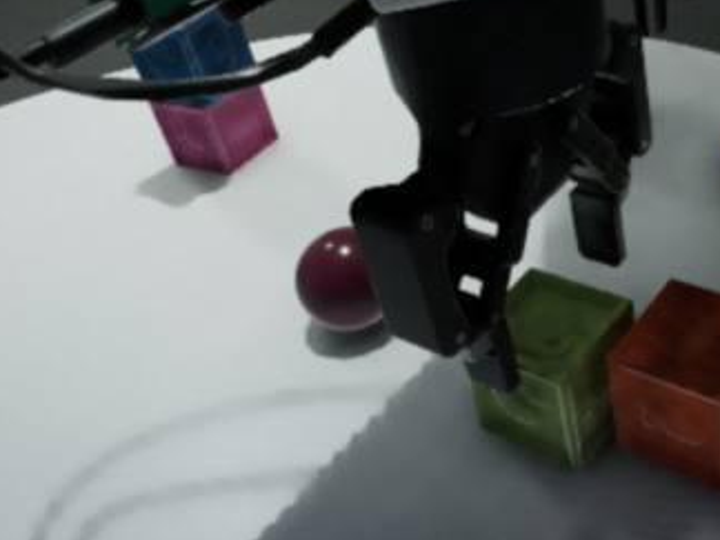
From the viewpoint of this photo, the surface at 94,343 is 0.51 m away.
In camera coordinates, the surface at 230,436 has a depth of 0.43 m.
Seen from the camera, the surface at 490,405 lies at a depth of 0.37 m.
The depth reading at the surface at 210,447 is 0.42 m.
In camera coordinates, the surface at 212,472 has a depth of 0.41 m.
